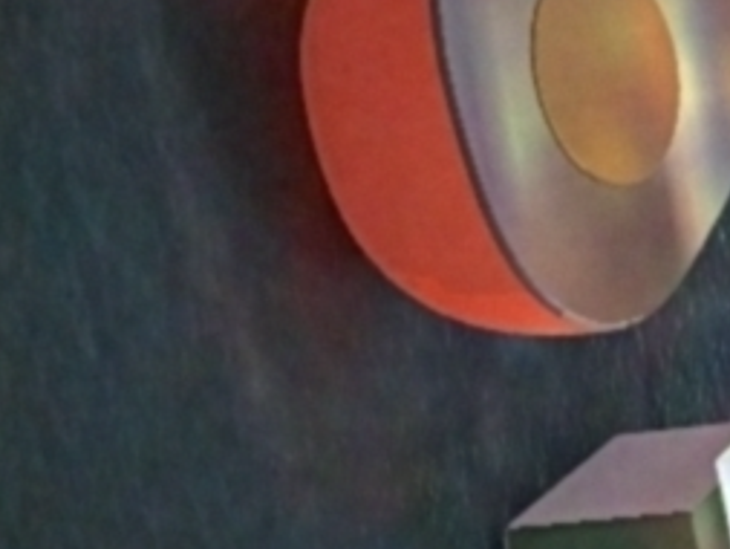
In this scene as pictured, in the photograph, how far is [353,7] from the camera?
0.703 feet

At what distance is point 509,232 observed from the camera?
21.1 cm

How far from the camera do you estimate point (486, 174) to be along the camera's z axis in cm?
20.9

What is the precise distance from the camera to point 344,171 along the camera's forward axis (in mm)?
220

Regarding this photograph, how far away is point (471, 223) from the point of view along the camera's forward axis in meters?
0.211

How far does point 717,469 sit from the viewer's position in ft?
0.862

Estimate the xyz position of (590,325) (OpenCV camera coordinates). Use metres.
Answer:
(0.019, 0.004, 0.218)

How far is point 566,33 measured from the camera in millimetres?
218

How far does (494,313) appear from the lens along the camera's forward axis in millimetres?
218

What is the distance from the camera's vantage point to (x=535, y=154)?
0.703 ft
